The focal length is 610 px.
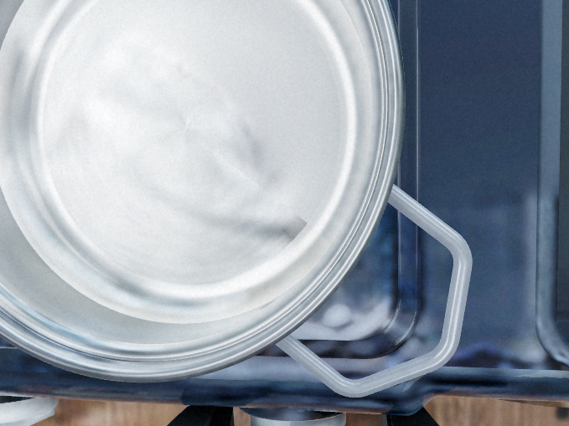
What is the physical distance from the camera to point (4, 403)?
0.603 ft

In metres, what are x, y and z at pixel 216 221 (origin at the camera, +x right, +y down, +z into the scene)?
(-0.016, 0.002, 0.142)

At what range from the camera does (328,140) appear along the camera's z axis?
13.6 cm

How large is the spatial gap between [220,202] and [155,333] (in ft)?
0.109

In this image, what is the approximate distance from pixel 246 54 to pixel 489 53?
54mm

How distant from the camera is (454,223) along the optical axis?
13.9 centimetres

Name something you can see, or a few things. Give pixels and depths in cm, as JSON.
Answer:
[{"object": "silver pot", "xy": [135, 174], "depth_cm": 14.6}]

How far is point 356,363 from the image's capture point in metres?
0.145

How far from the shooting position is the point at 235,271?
14.1 centimetres

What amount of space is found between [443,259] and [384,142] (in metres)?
0.045

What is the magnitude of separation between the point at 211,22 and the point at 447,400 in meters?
0.127

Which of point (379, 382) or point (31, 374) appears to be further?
point (31, 374)

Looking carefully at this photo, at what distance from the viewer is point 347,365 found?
146 millimetres

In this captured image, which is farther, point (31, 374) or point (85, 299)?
point (31, 374)

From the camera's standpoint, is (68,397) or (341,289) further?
(68,397)

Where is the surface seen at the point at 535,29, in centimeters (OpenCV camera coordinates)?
(5.5, -4.0, 13.4)

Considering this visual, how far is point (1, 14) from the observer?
140 mm

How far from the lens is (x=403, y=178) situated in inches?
5.65
